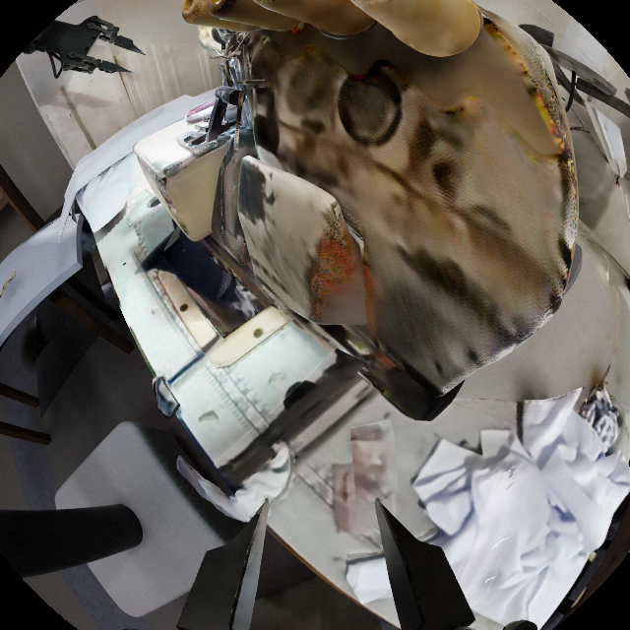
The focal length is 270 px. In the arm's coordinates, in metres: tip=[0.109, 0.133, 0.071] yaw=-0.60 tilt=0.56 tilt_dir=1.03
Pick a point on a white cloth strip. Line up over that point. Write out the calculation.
White cloth strip: at (272, 472)
Spot straight below the gripper: (323, 481)
Offset right in the image ≈ -0.030 m
Offset up in the image ≈ 0.007 m
Image right, in the arm's axes = (cos(yaw), sin(yaw)) = (cos(-0.60), sin(-0.60)) = (0.825, -0.565)
Image up, in the arm's axes = (-sin(yaw), cos(yaw)) = (0.565, 0.825)
Move = offset right * image right + offset up * image up = -0.030 * (0.825, -0.565) + 0.007 * (0.565, 0.825) = (-0.021, 0.023) m
Goal = tip + move = (0.109, 0.133) + (-0.021, 0.023) = (0.088, 0.156) m
Length of the move = sqrt((-0.021)^2 + 0.023^2) = 0.031 m
Lined up before moving (within 0.02 m)? 0.031 >= 0.02, so no
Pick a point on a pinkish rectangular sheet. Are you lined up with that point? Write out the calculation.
Pinkish rectangular sheet: at (365, 460)
Spot straight below the gripper: (323, 481)
Offset right in the image ≈ 0.026 m
Offset up in the image ≈ 0.014 m
Image right, in the arm's axes = (cos(yaw), sin(yaw)) = (cos(-0.60), sin(-0.60)) = (0.825, -0.565)
Image up, in the arm's axes = (-sin(yaw), cos(yaw)) = (0.565, 0.825)
Move = offset right * image right + offset up * image up = 0.026 * (0.825, -0.565) + 0.014 * (0.565, 0.825) = (0.029, -0.003) m
Goal = tip + move = (0.109, 0.133) + (0.029, -0.003) = (0.138, 0.130) m
Length of the move = sqrt(0.029^2 + (-0.003)^2) = 0.029 m
Lined up (within 0.02 m)? 0.029 >= 0.02, so no
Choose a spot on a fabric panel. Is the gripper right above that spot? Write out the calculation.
Fabric panel: at (96, 207)
Spot straight below the gripper: (323, 481)
Offset right in the image ≈ -0.294 m
Offset up in the image ≈ 0.272 m
Image right, in the arm's axes = (cos(yaw), sin(yaw)) = (cos(-0.60), sin(-0.60)) = (0.825, -0.565)
Image up, in the arm's axes = (-sin(yaw), cos(yaw)) = (0.565, 0.825)
Move = offset right * image right + offset up * image up = -0.294 * (0.825, -0.565) + 0.272 * (0.565, 0.825) = (-0.089, 0.391) m
Goal = tip + move = (0.109, 0.133) + (-0.089, 0.391) = (0.020, 0.524) m
Length of the move = sqrt((-0.089)^2 + 0.391^2) = 0.401 m
Lined up (within 0.02 m)? 0.401 >= 0.02, so no
